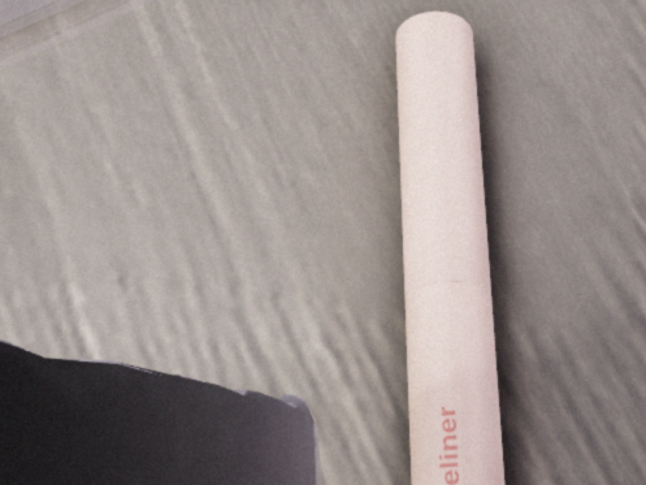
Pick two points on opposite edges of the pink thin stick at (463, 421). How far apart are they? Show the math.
Actual size: about 1.2 cm
Edge pixels: (409, 424), (500, 420)
Size in the image = sqrt((500 - 409)^2 + (424 - 420)^2) = 91 px
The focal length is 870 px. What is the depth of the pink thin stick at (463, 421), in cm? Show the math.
Depth = focal length * actual size / size in the image = 870 * 1.2 / 91 = 11.5 cm
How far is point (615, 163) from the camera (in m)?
0.14
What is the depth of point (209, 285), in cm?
12.9
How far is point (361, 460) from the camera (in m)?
0.12
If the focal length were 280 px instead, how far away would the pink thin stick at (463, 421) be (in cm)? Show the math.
Depth = focal length * actual size / size in the image = 280 * 1.2 / 91 = 3.7 cm
